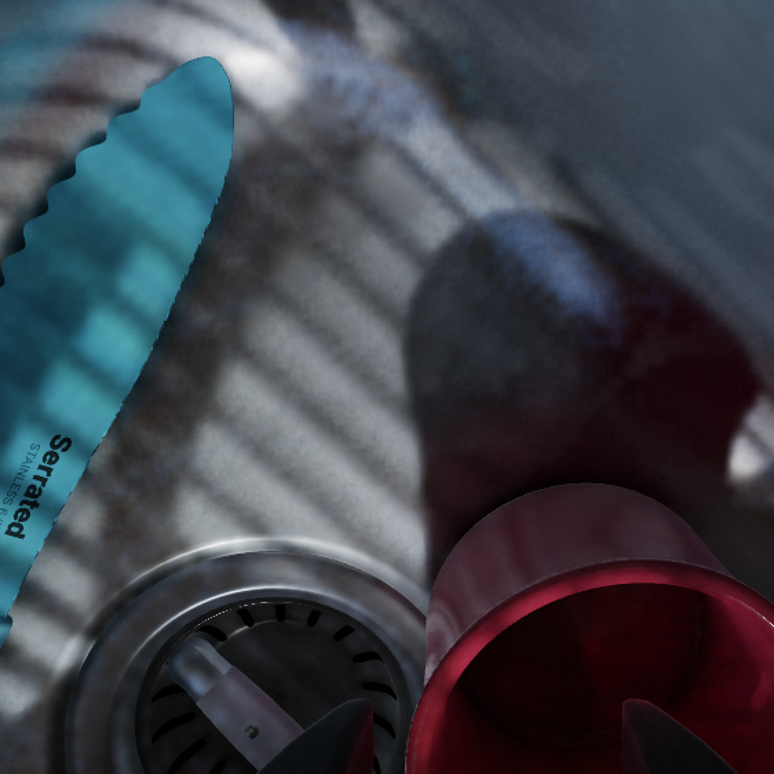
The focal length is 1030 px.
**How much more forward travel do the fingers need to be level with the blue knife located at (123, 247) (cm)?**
around 9 centimetres

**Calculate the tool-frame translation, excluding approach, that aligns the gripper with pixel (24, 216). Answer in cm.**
left: 12 centimetres, up: 8 centimetres

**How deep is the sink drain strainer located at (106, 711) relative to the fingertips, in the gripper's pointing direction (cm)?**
around 10 centimetres

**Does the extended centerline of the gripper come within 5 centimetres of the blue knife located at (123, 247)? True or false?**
false

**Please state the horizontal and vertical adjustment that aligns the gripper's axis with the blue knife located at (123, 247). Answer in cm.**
left: 9 centimetres, up: 8 centimetres

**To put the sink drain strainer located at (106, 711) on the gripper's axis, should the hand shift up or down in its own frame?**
down

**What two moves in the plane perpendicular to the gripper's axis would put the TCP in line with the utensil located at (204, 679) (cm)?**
left: 8 centimetres, down: 5 centimetres

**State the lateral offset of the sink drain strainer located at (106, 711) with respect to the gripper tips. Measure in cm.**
left: 11 centimetres

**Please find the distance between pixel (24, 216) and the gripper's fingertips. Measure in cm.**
around 17 centimetres

